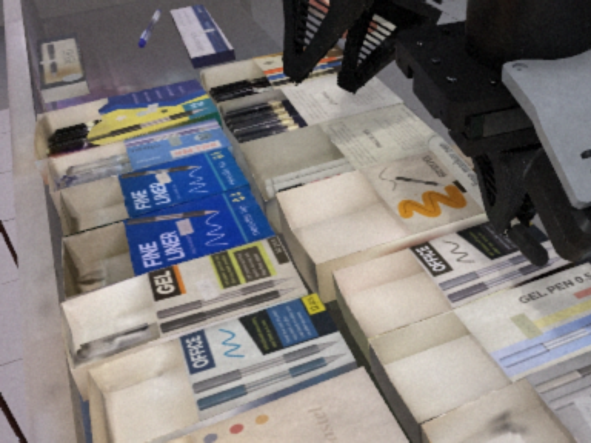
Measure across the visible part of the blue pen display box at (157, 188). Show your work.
Real size: about 14.6 cm
Opposite edges: (60, 214), (238, 167)
Size in the image = sqrt((238 - 60)^2 + (214 - 167)^2) = 184 px
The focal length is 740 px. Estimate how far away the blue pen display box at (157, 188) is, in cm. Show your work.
Depth = focal length * real size / size in the image = 740 * 14.6 / 184 = 58.7 cm
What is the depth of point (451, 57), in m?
0.305
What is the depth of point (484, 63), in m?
0.298
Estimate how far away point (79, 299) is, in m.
0.481
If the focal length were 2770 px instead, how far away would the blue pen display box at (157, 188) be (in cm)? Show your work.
Depth = focal length * real size / size in the image = 2770 * 14.6 / 184 = 219.8 cm
